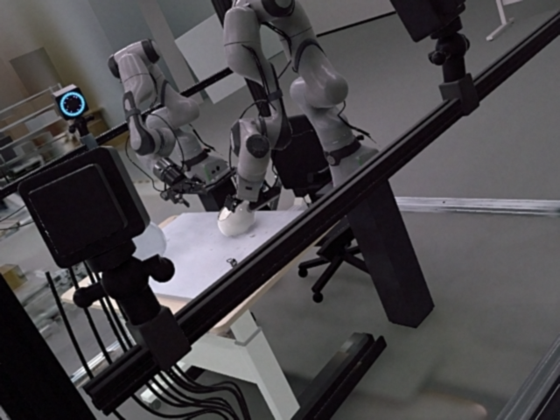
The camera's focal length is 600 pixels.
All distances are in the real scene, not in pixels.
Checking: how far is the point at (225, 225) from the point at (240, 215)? 0.06 m
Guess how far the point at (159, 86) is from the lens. 2.56 m
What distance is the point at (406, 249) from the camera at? 2.17 m
